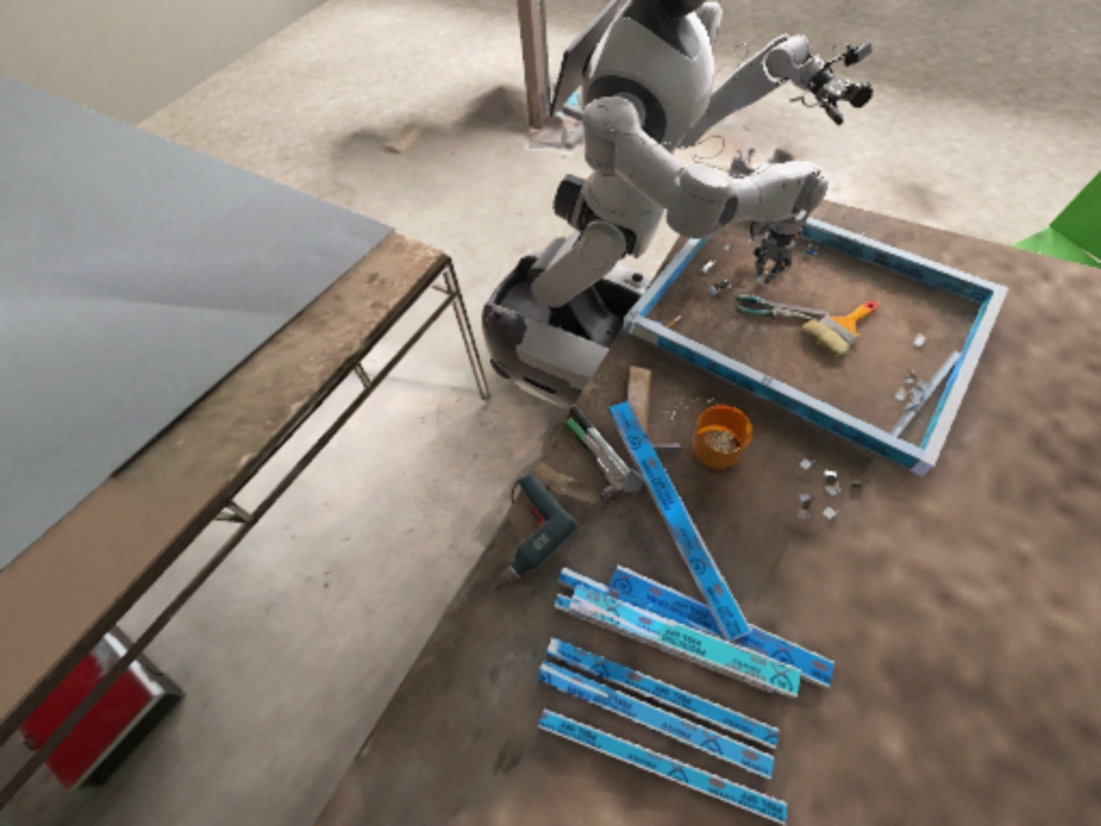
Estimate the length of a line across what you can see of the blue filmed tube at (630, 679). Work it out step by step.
Real size: about 42.3 cm
Opposite edges: (548, 645), (778, 740)
Apparent size = sqrt((778 - 548)^2 + (740 - 645)^2) = 249 px
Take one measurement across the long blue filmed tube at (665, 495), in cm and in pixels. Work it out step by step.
Real size: about 53.6 cm
Opposite edges: (618, 404), (739, 636)
Apparent size = sqrt((739 - 618)^2 + (636 - 404)^2) = 262 px
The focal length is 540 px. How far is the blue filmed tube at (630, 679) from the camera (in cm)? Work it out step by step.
Depth = focal length * real size / apparent size = 540 * 42.3 / 249 = 91.7 cm
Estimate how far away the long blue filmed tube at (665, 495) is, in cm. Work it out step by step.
Depth = focal length * real size / apparent size = 540 * 53.6 / 262 = 110.5 cm
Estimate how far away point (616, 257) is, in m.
1.673
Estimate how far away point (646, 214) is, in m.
1.551
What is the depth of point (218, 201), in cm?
186.7
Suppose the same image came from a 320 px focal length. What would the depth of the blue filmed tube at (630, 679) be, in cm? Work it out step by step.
Depth = focal length * real size / apparent size = 320 * 42.3 / 249 = 54.4 cm
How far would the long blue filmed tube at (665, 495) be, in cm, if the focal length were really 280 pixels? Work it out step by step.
Depth = focal length * real size / apparent size = 280 * 53.6 / 262 = 57.3 cm
